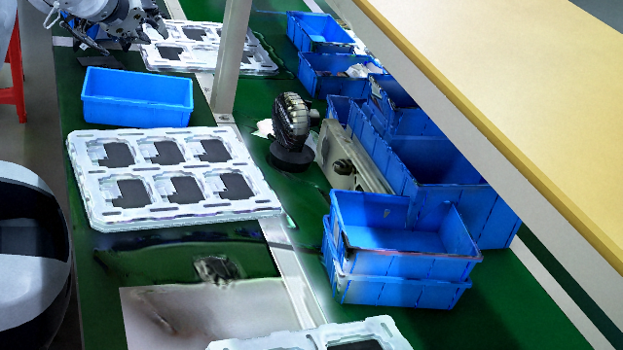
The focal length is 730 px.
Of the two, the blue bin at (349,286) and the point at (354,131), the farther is the point at (354,131).
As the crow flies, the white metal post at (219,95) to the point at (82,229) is 1.6 feet.
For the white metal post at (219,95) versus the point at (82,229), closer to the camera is the point at (82,229).
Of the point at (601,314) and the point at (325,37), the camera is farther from the point at (325,37).
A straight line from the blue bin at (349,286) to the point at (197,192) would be 1.1 feet long.
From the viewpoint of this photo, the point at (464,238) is 3.7 feet away.
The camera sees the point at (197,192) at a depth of 4.1 feet.
